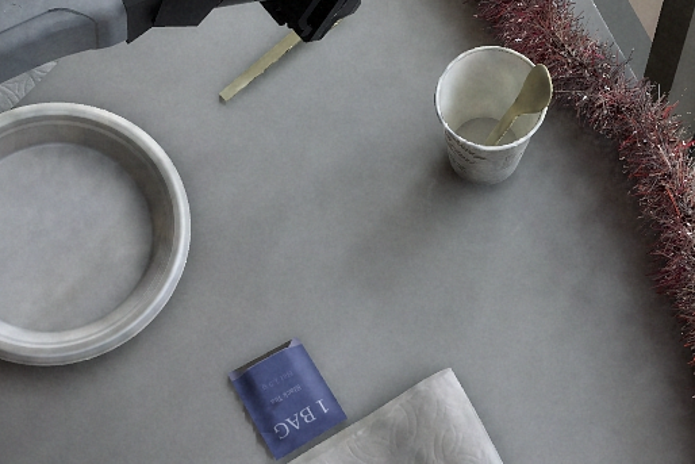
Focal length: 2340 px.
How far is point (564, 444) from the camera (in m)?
1.838
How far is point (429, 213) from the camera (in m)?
1.916
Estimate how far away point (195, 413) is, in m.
1.846
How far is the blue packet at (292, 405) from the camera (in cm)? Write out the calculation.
Physical size ≈ 8.0 cm
Edges: (262, 354), (312, 439)
Size in the image = √((312 − 262)² + (439 − 354)²) = 99 px
Distance = focal length × physical size ÷ size in the image = 2340 × 8.0 ÷ 99 = 189.1 cm
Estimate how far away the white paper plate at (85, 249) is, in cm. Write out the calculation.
Physical size ≈ 22.2 cm
Edges: (51, 103), (51, 365)
Size in the image = 365 − 103 = 262 px
Distance = focal length × physical size ÷ size in the image = 2340 × 22.2 ÷ 262 = 198.3 cm
